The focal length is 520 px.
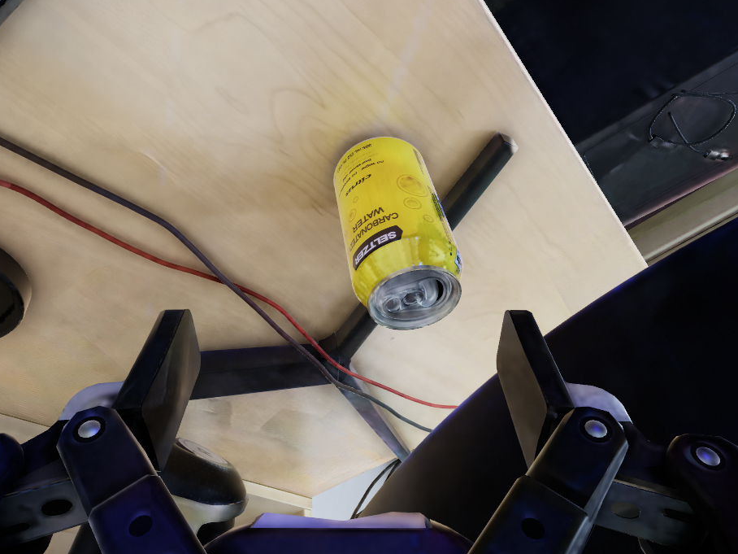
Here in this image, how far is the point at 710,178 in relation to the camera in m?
0.855

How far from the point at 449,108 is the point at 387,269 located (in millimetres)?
137

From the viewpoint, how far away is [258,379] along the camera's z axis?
19.86 inches

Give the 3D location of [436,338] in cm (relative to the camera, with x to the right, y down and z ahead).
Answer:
(7.1, 6.5, 54.5)

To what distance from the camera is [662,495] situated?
3.88 inches

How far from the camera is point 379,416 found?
2.016ft

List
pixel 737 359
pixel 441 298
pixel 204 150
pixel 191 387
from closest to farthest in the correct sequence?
pixel 191 387
pixel 737 359
pixel 441 298
pixel 204 150

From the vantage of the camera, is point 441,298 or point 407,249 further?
point 441,298

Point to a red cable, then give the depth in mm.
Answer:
(49,205), 347 mm

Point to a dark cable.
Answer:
(81, 182)

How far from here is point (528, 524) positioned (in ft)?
0.268

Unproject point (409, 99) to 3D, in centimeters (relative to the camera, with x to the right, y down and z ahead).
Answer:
(2.6, -11.6, 33.5)

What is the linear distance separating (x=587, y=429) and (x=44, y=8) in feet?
1.035

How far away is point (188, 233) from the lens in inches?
15.30

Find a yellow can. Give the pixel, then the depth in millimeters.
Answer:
(377, 172), 318 millimeters

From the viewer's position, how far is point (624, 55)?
791 millimetres

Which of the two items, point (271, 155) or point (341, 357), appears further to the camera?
point (341, 357)

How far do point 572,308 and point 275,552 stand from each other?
51.3cm

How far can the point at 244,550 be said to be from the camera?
0.275 feet

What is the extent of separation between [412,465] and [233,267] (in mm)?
216
